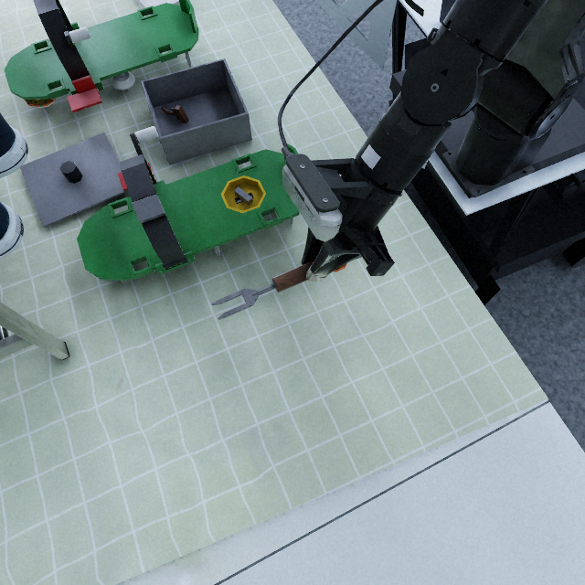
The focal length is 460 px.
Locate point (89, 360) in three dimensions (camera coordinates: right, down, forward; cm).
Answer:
(-23.8, 8.0, 53.4)

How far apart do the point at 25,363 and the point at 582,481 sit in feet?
2.066

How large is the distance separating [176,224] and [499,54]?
37.5 cm

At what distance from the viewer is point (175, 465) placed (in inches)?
19.17

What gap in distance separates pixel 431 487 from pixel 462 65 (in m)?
0.399

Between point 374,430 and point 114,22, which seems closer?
point 374,430

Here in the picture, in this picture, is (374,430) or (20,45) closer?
(374,430)

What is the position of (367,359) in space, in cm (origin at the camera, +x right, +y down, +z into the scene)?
(8.8, 7.8, 52.9)

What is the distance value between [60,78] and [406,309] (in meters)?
0.577

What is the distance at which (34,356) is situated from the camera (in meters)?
0.537

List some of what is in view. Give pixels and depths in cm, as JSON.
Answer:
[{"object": "fork", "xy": [291, 276], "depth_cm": 51.0}, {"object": "box lid", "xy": [88, 160], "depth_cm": 63.8}, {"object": "tub", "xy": [204, 133], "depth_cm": 61.5}, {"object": "silver metal shoe rack", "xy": [26, 337], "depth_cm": 45.6}]

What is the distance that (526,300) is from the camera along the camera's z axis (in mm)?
1360

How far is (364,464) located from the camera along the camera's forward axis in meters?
0.484

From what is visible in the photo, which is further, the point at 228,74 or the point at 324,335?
the point at 228,74

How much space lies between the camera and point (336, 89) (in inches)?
67.12

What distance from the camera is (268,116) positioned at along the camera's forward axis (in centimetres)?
67.7

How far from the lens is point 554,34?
0.431 metres

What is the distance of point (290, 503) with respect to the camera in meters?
0.471
